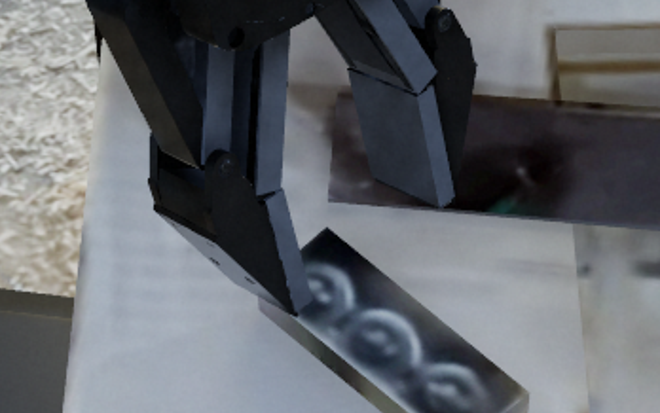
From this vantage point, how far off is pixel (245, 88)? Tell me briefly.
Pixel (245, 88) has a depth from the camera of 45.2 cm.
Depth estimate for the dark rectangular block near (399, 366), please. Tell me briefly.
Measured from the camera, the dark rectangular block near (399, 366) is 50.2 cm away.
Find the depth of pixel (499, 182). Tell me briefly.
Pixel (499, 182) is at a depth of 55.3 cm.
Need to know the nearer one: pixel (190, 46) or pixel (471, 156). Tell me briefly.
Between pixel (190, 46) and pixel (471, 156), the one that comes first in depth is pixel (190, 46).
Pixel (480, 141) closer than pixel (167, 213)?
No.
From this vantage point, how far off is pixel (429, 33)? Tell me briefly.
The estimated depth of pixel (429, 33) from the camera is 48.4 cm.
